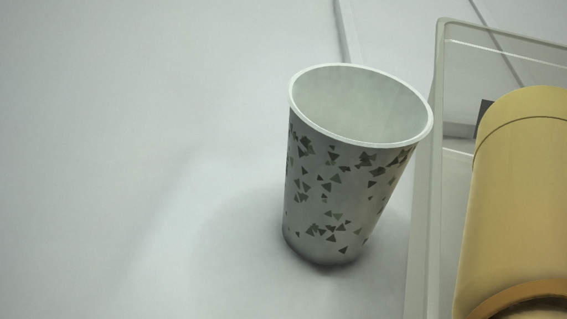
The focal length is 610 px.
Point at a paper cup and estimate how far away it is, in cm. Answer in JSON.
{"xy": [384, 121], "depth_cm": 40.0}
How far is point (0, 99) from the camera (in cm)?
49.0
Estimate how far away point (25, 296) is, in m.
0.349
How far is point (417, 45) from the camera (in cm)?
66.1
